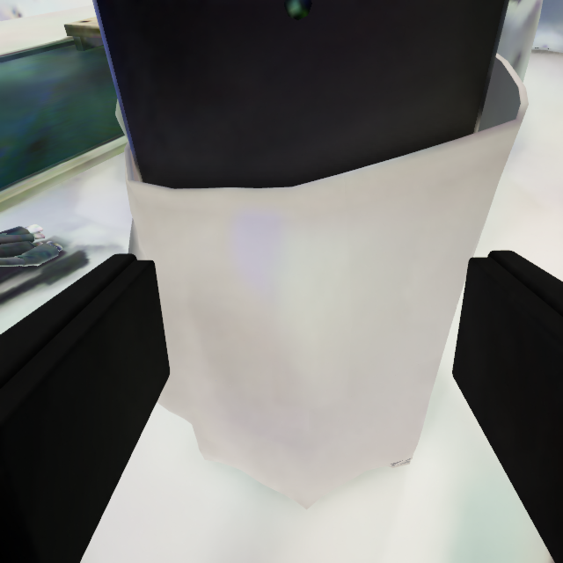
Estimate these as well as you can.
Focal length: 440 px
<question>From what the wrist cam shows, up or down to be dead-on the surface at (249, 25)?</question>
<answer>up</answer>
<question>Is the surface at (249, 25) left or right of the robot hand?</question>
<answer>left</answer>
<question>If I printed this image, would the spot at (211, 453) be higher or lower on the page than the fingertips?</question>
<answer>lower</answer>
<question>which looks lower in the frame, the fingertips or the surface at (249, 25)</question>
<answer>the fingertips</answer>
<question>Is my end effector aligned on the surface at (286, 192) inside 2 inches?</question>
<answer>yes</answer>
